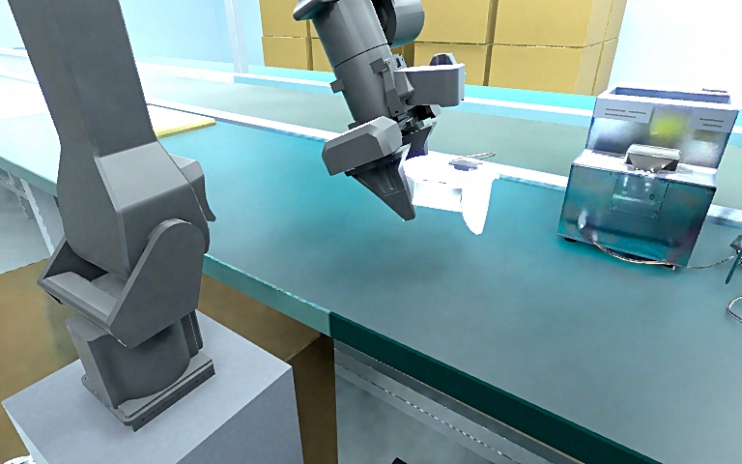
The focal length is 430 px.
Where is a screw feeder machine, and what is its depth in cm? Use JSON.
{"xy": [666, 129], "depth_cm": 44.2}
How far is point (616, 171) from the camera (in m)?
0.428
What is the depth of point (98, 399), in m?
0.287
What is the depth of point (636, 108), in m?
0.451
